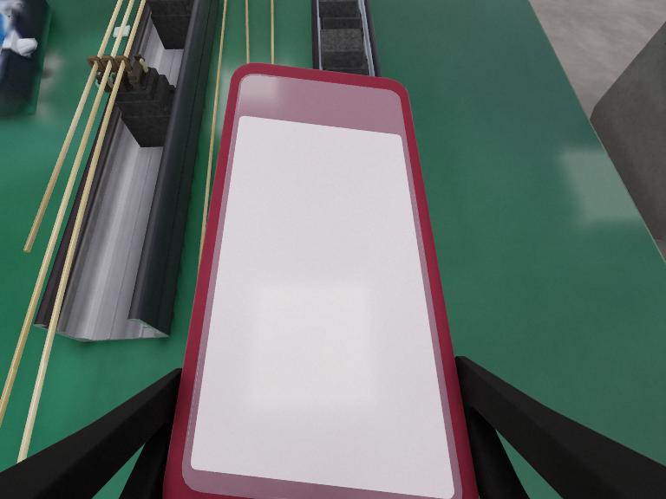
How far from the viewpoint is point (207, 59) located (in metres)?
0.345

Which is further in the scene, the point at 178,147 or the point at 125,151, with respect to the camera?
the point at 125,151

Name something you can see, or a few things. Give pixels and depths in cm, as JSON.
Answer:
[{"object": "thin yellow rod", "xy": [13, 371], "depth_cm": 16.1}, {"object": "smartphone", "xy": [314, 281], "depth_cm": 11.5}, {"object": "thin yellow rods", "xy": [50, 339], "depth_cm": 16.8}]

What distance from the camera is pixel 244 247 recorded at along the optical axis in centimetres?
11.9

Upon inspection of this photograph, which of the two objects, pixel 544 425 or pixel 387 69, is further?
pixel 387 69

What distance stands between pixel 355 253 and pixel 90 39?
430mm

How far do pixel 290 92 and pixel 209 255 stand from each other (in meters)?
0.083

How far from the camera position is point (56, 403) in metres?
0.212

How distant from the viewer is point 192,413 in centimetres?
9.7

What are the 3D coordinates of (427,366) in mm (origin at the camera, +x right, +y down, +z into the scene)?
(28, 35, 104)

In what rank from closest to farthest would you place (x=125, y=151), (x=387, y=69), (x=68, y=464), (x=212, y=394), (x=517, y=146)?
(x=68, y=464)
(x=212, y=394)
(x=125, y=151)
(x=517, y=146)
(x=387, y=69)

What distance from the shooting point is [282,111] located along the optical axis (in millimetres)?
148

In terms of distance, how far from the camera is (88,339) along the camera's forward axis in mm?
223

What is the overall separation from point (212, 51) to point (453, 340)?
14.32 inches

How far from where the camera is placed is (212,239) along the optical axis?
0.396 feet

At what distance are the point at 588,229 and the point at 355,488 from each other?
0.278 meters

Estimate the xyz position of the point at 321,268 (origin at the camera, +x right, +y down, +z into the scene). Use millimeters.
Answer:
(-4, 6, 117)

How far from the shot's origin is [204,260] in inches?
4.62
